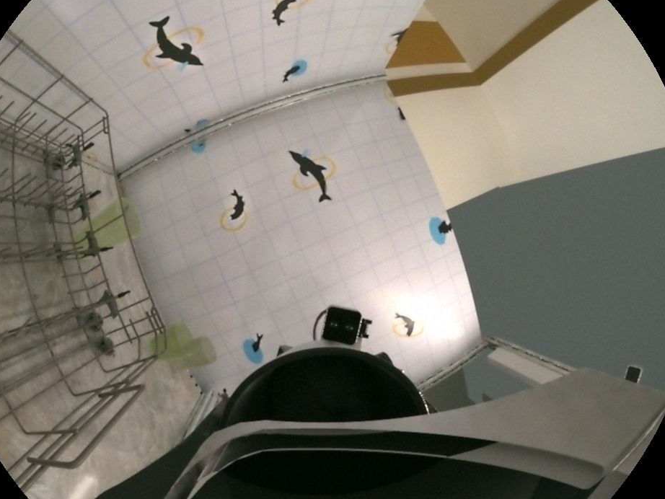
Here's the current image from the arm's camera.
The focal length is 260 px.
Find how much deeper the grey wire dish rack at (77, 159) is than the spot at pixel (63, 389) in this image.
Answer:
11.0 cm.
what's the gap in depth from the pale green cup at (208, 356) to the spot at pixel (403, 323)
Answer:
19.2 cm.
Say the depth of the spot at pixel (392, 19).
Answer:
48.7 cm.
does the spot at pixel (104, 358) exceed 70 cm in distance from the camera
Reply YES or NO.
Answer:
NO.
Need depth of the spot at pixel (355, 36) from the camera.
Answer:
52.8 cm.
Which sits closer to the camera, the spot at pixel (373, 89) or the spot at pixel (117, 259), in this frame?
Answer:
The spot at pixel (117, 259).
